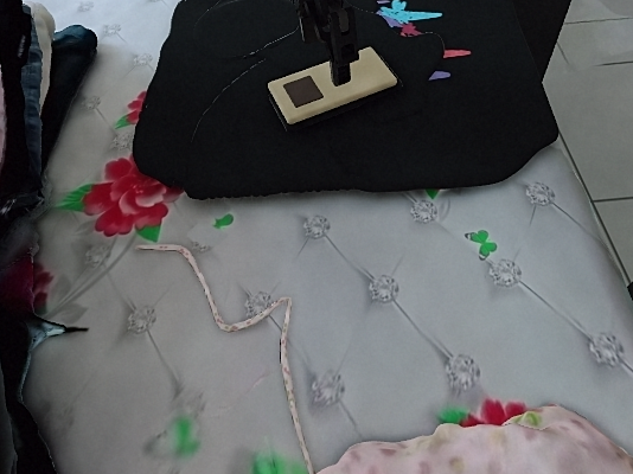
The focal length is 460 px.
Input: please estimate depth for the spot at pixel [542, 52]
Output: 963 millimeters
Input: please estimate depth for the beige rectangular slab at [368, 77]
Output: 578 millimeters
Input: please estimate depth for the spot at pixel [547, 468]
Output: 327 millimeters
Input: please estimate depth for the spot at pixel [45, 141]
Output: 640 millimeters
